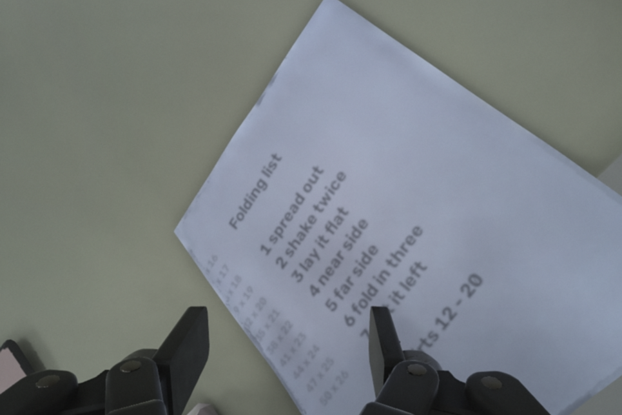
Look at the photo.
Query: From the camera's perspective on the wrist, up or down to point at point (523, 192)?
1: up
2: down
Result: 1
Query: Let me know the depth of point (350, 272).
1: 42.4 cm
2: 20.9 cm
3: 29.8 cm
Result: 2
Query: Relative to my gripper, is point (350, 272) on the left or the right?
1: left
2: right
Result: 2
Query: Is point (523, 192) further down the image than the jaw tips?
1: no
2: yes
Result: 1
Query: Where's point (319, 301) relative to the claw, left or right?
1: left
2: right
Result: 2
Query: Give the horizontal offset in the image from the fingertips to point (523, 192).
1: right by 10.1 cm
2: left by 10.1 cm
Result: 1
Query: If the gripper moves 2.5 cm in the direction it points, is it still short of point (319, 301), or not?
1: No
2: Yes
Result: 2
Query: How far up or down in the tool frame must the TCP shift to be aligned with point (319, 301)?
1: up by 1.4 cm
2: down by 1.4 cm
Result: 2
